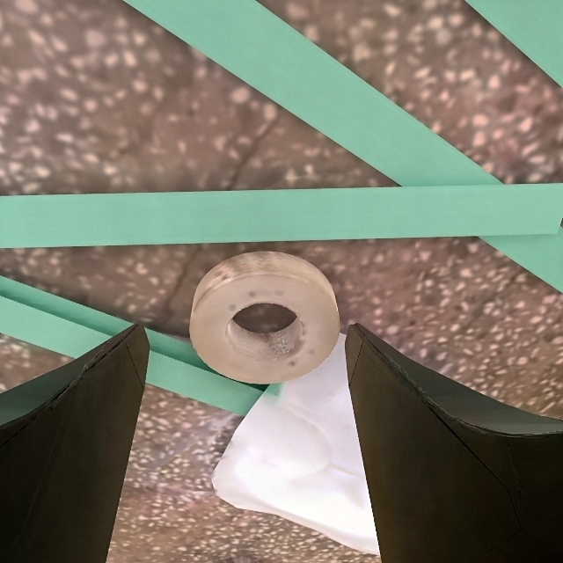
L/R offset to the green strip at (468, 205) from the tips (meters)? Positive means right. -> 0.061
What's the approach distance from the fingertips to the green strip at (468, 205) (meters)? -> 0.017
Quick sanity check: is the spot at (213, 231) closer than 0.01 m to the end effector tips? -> no
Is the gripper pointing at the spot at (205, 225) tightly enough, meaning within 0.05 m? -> yes
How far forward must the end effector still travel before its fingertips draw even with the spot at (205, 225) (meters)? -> 0.015
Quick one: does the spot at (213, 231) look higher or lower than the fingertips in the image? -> higher
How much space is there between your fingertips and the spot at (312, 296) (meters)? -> 0.020
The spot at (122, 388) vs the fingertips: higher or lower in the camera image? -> lower
